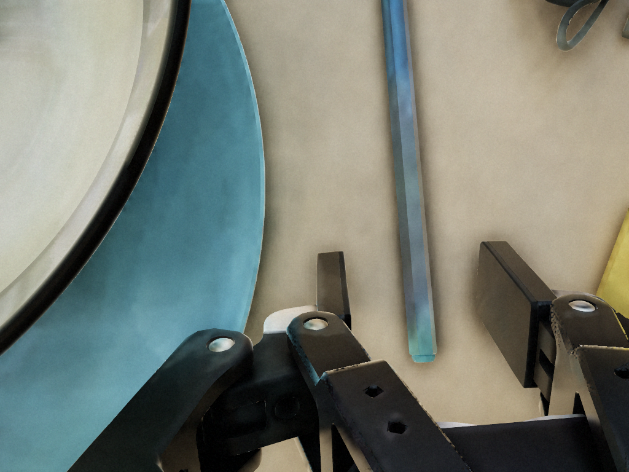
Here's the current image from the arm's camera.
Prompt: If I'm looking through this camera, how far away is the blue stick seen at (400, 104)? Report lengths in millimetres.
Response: roughly 180 millimetres

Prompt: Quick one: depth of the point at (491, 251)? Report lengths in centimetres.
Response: roughly 15.8 centimetres

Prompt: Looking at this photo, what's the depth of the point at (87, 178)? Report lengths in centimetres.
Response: roughly 13.9 centimetres

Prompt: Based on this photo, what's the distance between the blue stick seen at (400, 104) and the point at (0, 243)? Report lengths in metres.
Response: roughly 0.113 metres

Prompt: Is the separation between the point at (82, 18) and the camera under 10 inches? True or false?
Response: true

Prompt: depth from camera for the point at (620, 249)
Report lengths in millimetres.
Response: roughly 177 millimetres

